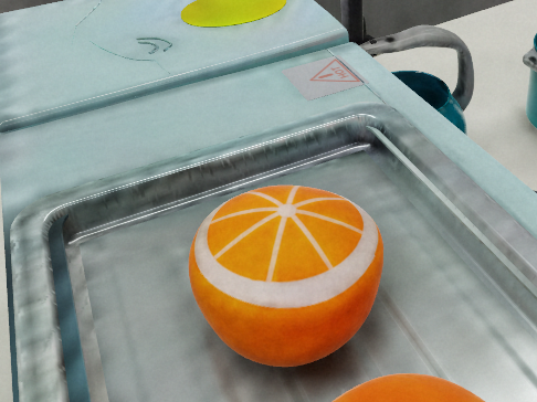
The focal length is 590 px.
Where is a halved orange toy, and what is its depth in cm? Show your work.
Pixel: (263, 294)
Edge pixels: (188, 276), (380, 276)
Apparent size = 380 - 188 = 192 px
True size: about 5.3 cm
Distance from the camera = focal length * true size / apparent size = 590 * 5.3 / 192 = 16.3 cm
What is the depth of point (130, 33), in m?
0.321
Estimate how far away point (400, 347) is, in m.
0.174
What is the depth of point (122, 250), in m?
0.211
